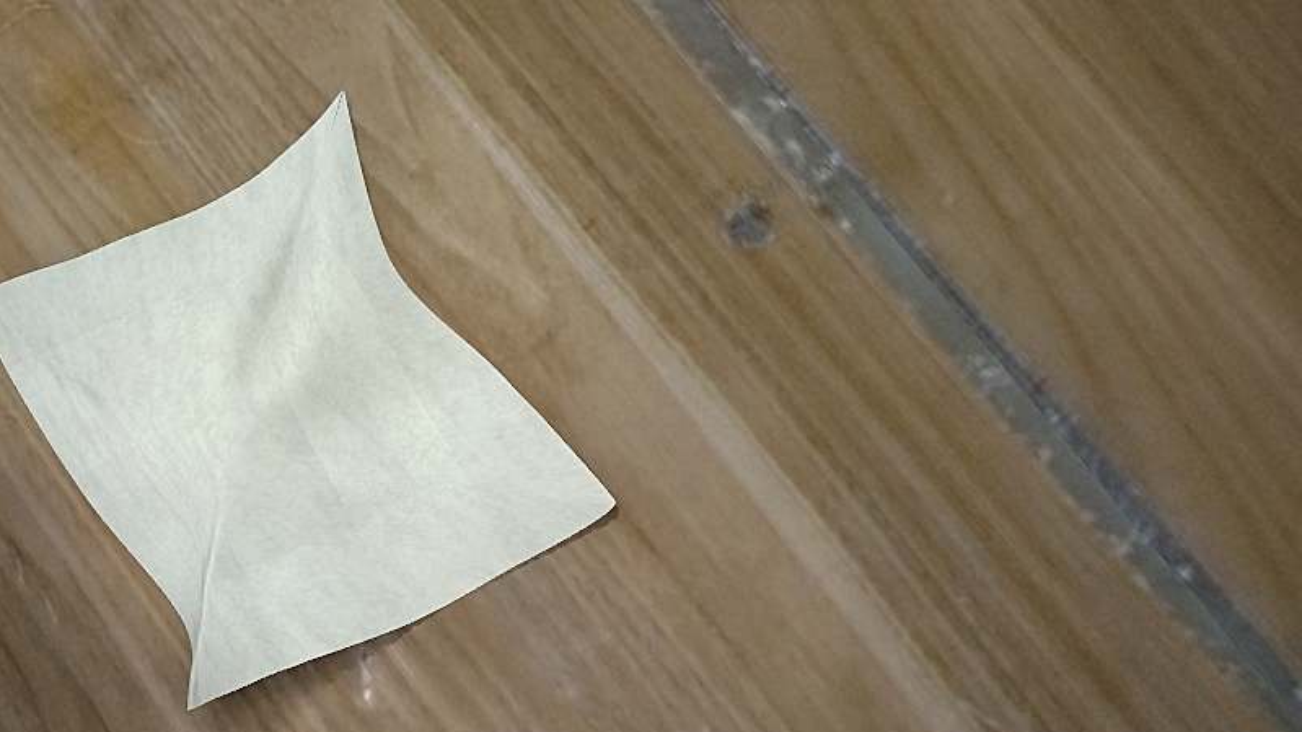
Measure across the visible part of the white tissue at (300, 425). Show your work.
Real size ≈ 14.1 cm
Edge pixels: (182, 215), (411, 622)
Size in pixels = √((411 − 182)² + (622 − 215)²) = 467 px
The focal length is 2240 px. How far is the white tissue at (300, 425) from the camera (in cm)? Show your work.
Distance from the camera = focal length × real size / size in pixels = 2240 × 14.1 / 467 = 67.6 cm
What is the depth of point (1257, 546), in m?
0.650
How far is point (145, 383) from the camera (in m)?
0.638
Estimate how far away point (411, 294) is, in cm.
65.6
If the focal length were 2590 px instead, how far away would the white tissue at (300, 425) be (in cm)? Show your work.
Distance from the camera = focal length × real size / size in pixels = 2590 × 14.1 / 467 = 78.2 cm
